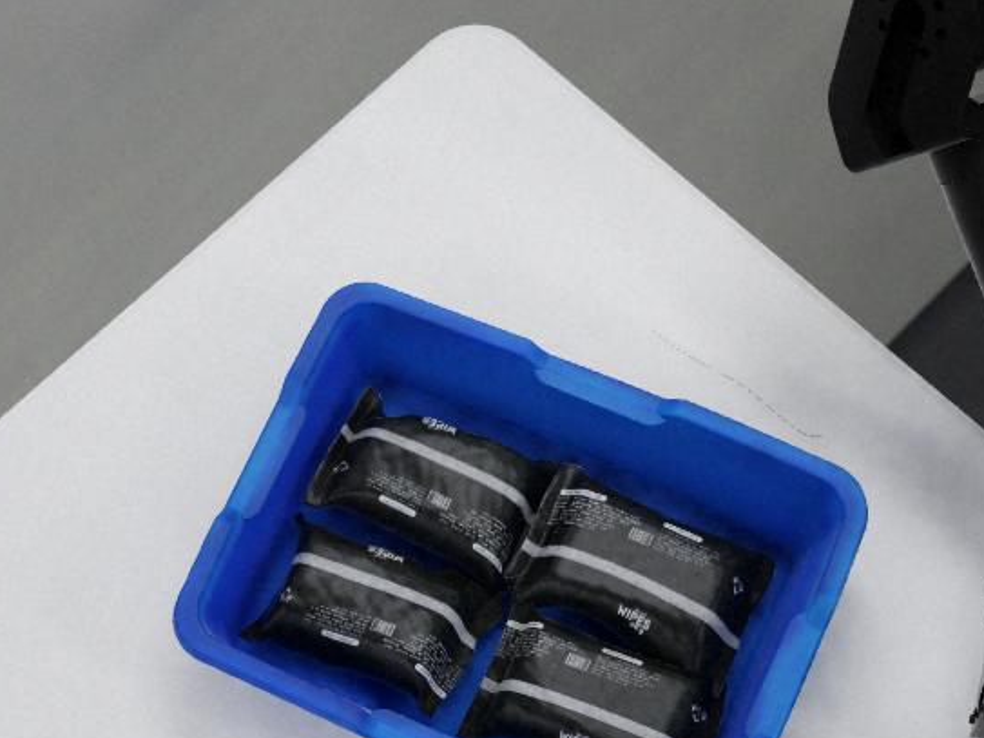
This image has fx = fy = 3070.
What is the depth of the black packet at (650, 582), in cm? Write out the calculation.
Physical size ≈ 12.9 cm
Edges: (531, 527), (744, 627)
Size in the image = √((744 - 531)² + (627 - 527)²) = 235 px
Depth = focal length · physical size / size in the image = 3070 · 12.9 / 235 = 168.5 cm
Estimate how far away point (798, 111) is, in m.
2.638
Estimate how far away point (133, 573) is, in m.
1.743
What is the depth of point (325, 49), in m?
2.698
